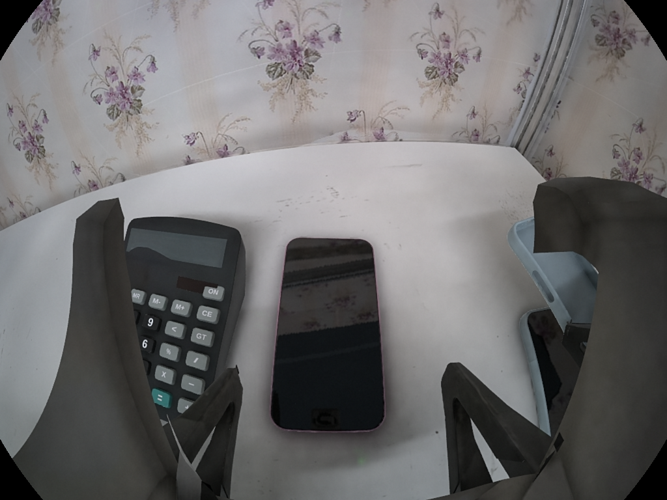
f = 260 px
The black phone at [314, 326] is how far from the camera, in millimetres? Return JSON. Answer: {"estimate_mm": 173}
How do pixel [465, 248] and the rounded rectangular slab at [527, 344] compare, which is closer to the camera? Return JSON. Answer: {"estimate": "rounded rectangular slab at [527, 344]"}
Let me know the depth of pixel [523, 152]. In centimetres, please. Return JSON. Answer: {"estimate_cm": 40.6}
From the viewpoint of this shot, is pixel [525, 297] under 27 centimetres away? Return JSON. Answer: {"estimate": true}
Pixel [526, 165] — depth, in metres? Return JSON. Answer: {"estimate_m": 0.335}
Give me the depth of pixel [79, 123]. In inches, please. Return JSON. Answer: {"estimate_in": 8.6}
